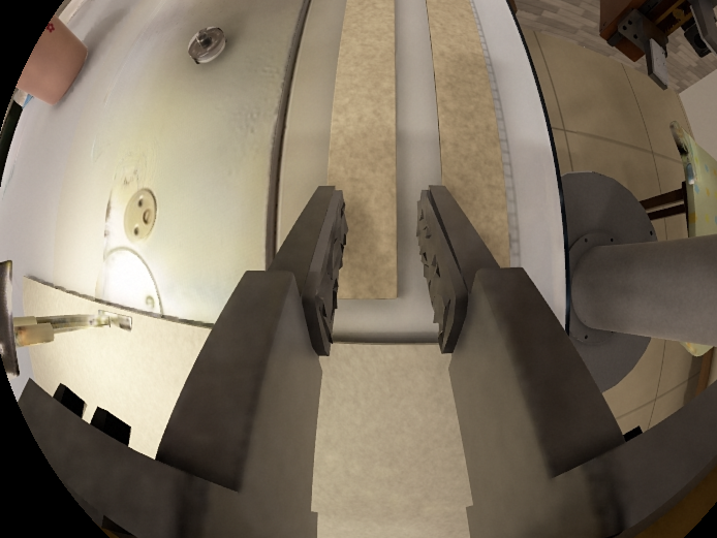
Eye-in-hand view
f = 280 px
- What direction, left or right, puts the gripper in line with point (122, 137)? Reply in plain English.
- Left, I think.
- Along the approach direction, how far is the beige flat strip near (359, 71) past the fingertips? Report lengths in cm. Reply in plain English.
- Something like 5.6 cm.
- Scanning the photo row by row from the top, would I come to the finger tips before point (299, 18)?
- No.
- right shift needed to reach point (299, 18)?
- No.
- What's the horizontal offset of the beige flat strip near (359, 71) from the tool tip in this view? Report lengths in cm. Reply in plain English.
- Looks like 0.8 cm left.
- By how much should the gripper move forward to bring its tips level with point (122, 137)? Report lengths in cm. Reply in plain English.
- 5.1 cm more.
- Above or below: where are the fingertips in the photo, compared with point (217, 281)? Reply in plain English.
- The fingertips appear above point (217, 281) in the photo.
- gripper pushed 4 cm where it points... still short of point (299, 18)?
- Yes.
